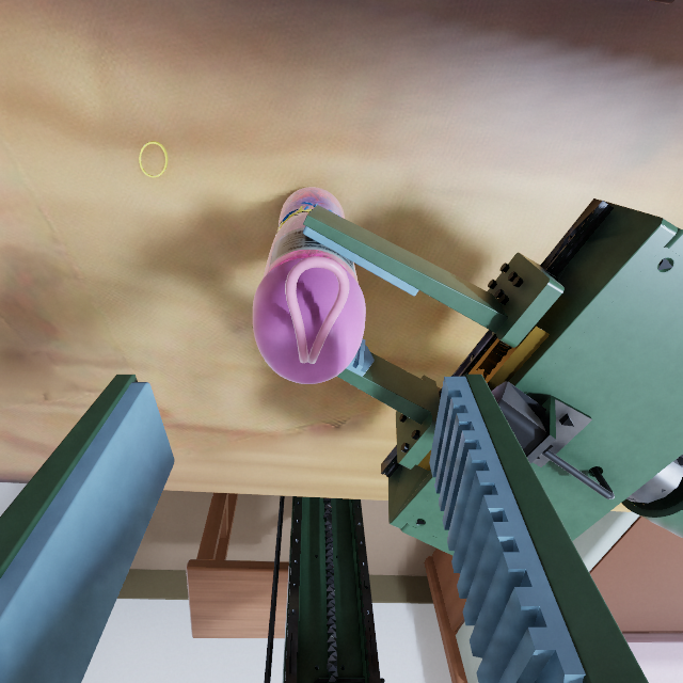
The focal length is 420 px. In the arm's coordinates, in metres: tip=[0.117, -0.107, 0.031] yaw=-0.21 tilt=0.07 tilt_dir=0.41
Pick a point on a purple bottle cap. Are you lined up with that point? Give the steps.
Purple bottle cap: pixel (296, 307)
Spot straight below the gripper: (305, 344)
Error right in the image: about -0.001 m
Error up in the image: about 0.011 m
Image right, in the arm's axes = (cos(yaw), sin(yaw)) = (cos(-0.21), sin(-0.21)) = (0.978, -0.208)
Image up, in the arm's axes = (-sin(yaw), cos(yaw)) = (0.208, 0.978)
Move = error right * image right + error up * image up = -0.001 * (0.978, -0.208) + 0.011 * (0.208, 0.978) = (0.001, 0.011) m
New position = tip + move = (0.117, -0.107) + (0.001, 0.011) = (0.118, -0.096) m
Length of the move = sqrt(0.001^2 + 0.011^2) = 0.011 m
Lined up (within 0.02 m)? 0.011 < 0.02, so yes
